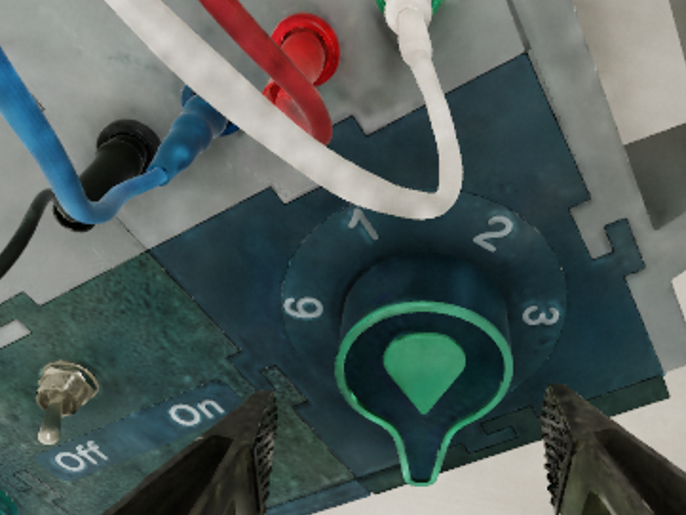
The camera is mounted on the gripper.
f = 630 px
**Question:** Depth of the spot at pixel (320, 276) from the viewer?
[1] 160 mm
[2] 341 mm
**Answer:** 1

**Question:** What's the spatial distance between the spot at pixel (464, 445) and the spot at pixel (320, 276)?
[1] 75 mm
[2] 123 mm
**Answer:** 1

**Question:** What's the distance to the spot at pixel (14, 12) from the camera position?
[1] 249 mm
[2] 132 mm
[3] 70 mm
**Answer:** 2

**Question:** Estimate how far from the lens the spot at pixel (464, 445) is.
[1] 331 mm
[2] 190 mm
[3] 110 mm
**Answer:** 2

